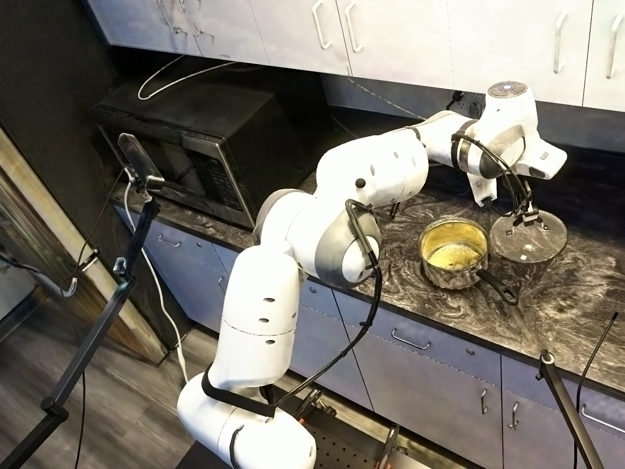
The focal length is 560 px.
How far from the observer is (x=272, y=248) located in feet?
2.617

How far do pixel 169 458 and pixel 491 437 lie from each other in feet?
4.199

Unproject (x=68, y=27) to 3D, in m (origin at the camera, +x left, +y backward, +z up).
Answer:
(0.792, -1.824, 0.670)

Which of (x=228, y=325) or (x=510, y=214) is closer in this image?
(x=228, y=325)

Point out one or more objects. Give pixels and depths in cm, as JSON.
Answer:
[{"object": "cupboard door", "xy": [404, 375], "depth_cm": 169.9}, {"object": "steel pot", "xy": [460, 231], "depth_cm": 146.2}]

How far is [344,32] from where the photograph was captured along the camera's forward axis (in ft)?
4.186

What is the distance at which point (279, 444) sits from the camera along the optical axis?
800mm

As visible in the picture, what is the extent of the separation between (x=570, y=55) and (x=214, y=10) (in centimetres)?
89.5

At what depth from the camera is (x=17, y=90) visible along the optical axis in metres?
1.748

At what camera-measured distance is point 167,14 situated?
5.242 feet

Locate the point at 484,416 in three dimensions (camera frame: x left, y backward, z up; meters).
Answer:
(-0.484, -1.583, -0.512)

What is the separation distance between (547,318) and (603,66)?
572 millimetres

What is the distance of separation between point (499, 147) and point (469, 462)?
4.517 feet

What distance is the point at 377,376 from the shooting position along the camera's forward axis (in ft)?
5.989

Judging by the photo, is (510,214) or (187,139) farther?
(187,139)

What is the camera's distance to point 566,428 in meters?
1.377

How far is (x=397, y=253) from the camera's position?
1539mm

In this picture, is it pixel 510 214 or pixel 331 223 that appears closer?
pixel 331 223
